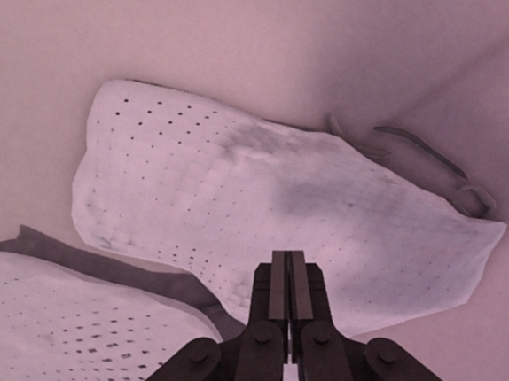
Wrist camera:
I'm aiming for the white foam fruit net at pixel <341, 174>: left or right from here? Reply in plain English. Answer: Measured against the claw, the white foam fruit net at pixel <341, 174> lies right.
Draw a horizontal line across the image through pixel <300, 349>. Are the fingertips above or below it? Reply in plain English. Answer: In the image, the fingertips are above pixel <300, 349>.
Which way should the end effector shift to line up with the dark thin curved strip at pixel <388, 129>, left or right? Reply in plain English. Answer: Relative to the end effector, the dark thin curved strip at pixel <388, 129> falls on the right.
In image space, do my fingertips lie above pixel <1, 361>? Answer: Yes.
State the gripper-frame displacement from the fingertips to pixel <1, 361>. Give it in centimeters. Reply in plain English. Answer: To bring the fingertips to pixel <1, 361>, the gripper must move 23 centimeters left, 15 centimeters down and 7 centimeters forward.
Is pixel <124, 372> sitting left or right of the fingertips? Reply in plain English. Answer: The lateral correction needed for pixel <124, 372> is to the left.
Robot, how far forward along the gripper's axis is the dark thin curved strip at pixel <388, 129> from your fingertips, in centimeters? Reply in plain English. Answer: Along the tool axis, the dark thin curved strip at pixel <388, 129> sits beyond the tool tip by 9 centimeters.
